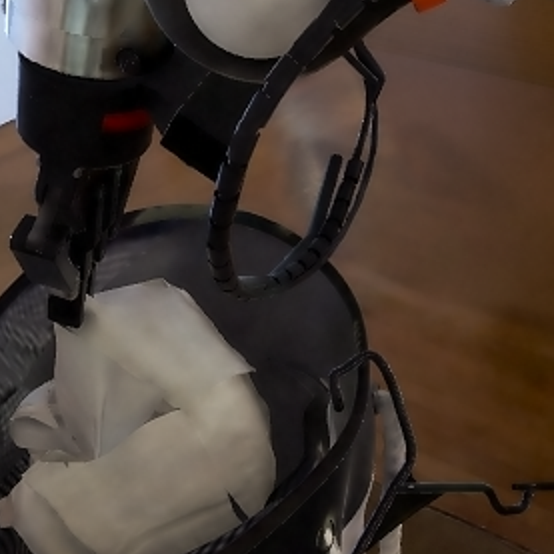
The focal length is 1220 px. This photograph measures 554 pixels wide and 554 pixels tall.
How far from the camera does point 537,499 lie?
1.970m

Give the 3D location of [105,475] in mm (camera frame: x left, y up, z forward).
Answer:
(101, -116, 709)

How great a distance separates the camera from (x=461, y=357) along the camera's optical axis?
232.3cm

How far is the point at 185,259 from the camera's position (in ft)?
3.105

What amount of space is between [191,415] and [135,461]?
0.143 ft

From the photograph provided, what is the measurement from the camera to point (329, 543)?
69.1cm

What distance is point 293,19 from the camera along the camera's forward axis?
0.495 meters

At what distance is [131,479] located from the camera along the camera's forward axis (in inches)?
28.02

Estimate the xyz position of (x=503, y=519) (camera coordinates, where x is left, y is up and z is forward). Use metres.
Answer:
(-0.365, -0.391, 1.938)

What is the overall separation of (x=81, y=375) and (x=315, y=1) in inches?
13.81

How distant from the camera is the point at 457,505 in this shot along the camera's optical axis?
6.479 feet

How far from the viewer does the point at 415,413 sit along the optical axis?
2189 millimetres

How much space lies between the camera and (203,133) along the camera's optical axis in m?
0.594

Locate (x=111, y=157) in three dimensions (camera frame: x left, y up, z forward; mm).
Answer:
(88, 63, 652)
